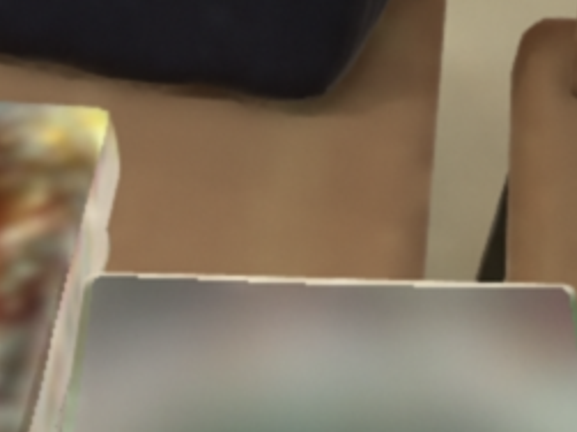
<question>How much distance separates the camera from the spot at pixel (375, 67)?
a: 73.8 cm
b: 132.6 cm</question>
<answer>a</answer>
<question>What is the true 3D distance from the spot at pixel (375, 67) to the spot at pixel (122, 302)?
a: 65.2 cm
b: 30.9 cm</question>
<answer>a</answer>
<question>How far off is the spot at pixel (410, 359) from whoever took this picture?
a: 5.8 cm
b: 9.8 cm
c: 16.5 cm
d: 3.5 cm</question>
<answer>b</answer>
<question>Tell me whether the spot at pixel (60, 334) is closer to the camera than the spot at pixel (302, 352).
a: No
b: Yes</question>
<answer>a</answer>
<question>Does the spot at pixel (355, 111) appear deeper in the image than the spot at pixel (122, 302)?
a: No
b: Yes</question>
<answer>b</answer>
